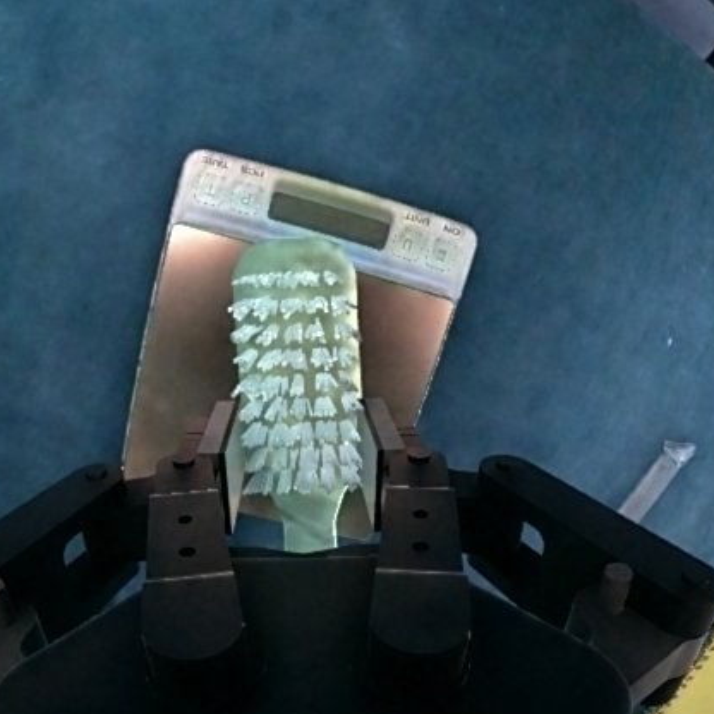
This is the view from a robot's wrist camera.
From the lens, the spot at <625, 342> is about 215 mm away.
The z-distance from the camera to the green long handled brush located at <306, 326> is 149 mm.
Judging by eye, the wrapped straw located at <658, 472> is 226 mm from the camera.
